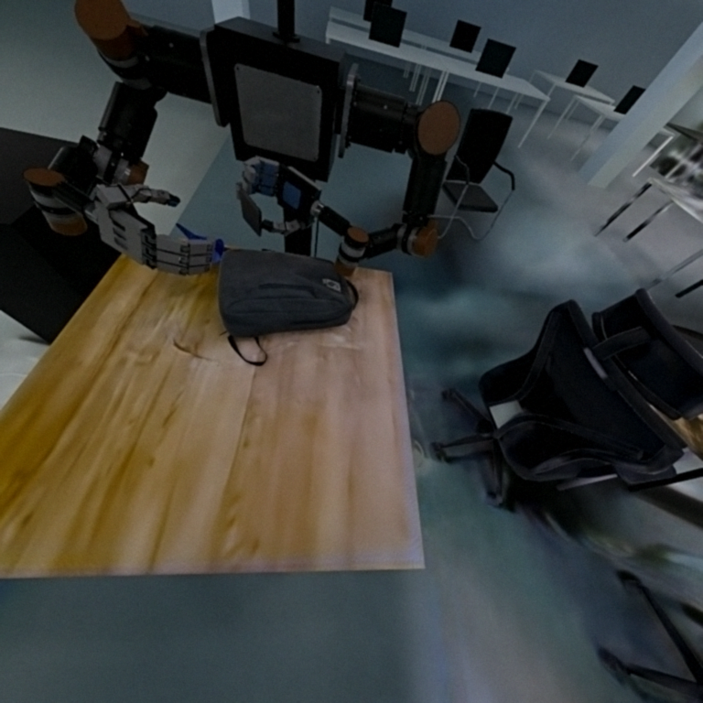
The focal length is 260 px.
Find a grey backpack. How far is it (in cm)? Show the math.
Pixel: (276, 288)
Endpoints: (217, 304), (351, 315)
Span in the image = √((351 - 217)² + (315 - 304)²) = 134 px
Actual span ≈ 41.2 cm
Depth = focal length × actual span / span in the image = 260 × 41.2 / 134 = 79.9 cm
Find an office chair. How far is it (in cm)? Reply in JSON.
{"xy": [556, 405], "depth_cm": 93.5}
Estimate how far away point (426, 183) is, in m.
0.764
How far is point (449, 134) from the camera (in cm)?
73.6
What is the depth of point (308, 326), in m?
0.841
